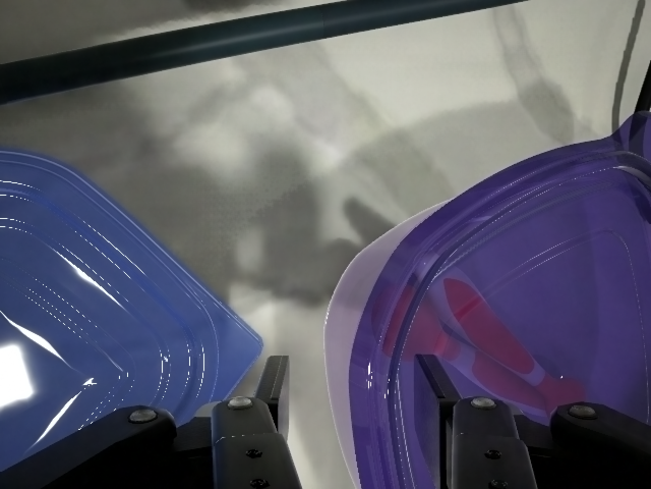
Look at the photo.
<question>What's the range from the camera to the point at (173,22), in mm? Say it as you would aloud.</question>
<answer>One hundred eighty-three millimetres.</answer>
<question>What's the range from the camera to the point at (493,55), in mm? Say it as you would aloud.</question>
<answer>Two hundred fifty-five millimetres.</answer>
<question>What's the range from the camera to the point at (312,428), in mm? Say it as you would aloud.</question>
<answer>Two hundred twenty-five millimetres.</answer>
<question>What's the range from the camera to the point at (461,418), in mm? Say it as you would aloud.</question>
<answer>One hundred thirteen millimetres.</answer>
